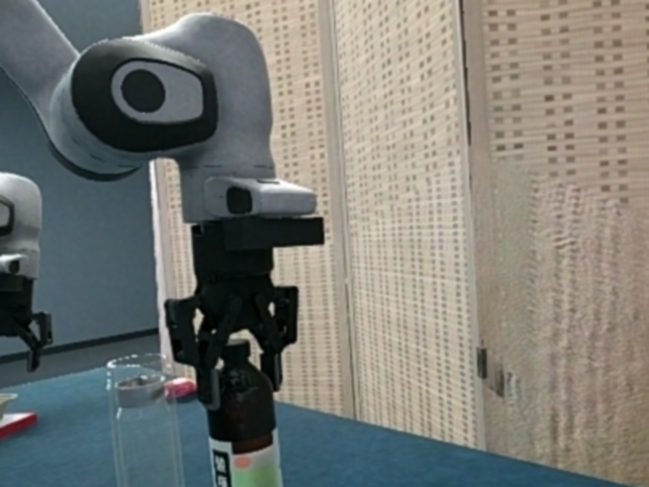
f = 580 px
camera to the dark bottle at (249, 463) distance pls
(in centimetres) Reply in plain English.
In camera coordinates, the dark bottle at (249, 463) has a depth of 52.2cm.
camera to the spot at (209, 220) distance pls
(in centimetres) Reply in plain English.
In camera coordinates, the spot at (209, 220) has a depth of 50.5cm.
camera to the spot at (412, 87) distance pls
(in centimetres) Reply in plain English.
In camera coordinates, the spot at (412, 87) has a depth of 90.9cm.
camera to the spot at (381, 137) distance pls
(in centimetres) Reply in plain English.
In camera coordinates, the spot at (381, 137) has a depth of 102.7cm.
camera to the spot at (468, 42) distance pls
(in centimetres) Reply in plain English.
In camera coordinates, the spot at (468, 42) has a depth of 76.4cm.
